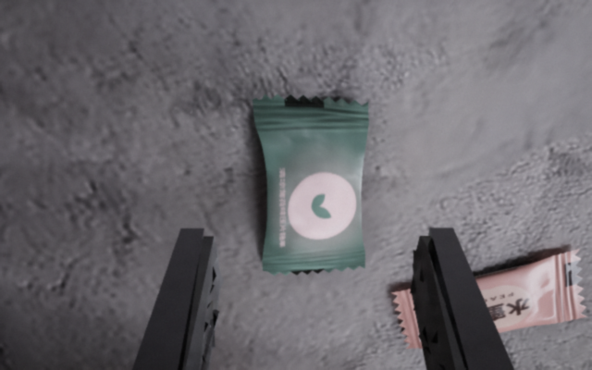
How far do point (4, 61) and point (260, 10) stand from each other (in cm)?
6.1

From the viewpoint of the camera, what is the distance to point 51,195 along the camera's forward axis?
5.80 inches

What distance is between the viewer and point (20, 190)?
0.147 m

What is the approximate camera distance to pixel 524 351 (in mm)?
169

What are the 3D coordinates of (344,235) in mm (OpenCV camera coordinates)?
(13, 13, 150)

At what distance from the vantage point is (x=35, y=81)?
135mm

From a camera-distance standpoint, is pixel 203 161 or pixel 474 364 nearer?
pixel 474 364

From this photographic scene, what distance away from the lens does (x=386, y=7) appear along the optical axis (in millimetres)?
128

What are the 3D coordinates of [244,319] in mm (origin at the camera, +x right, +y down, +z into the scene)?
(-15, 39, 164)

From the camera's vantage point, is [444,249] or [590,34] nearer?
[444,249]

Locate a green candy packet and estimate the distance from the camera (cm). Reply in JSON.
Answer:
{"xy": [314, 153], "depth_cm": 13.8}

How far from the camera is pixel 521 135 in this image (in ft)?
0.463

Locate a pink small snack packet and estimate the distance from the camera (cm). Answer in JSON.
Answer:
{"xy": [537, 291], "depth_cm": 15.6}

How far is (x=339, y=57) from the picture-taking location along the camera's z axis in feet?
0.437

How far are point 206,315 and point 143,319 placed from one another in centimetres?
7.5

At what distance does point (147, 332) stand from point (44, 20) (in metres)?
0.079

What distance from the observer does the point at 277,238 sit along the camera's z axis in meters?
0.149

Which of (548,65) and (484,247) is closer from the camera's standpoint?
(548,65)

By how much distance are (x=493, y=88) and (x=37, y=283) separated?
0.429 ft
